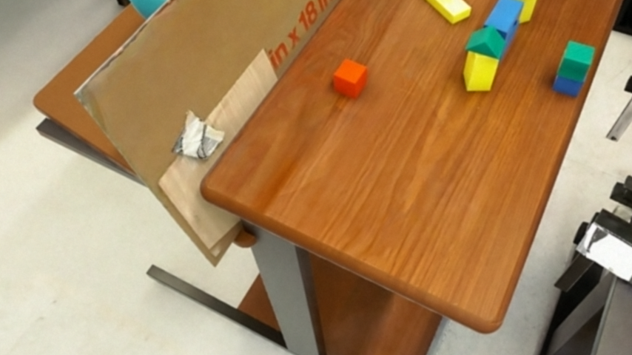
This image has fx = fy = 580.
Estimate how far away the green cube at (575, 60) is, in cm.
62.7
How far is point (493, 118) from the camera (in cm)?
68.3
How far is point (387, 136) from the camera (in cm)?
67.2
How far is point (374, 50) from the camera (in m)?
0.748
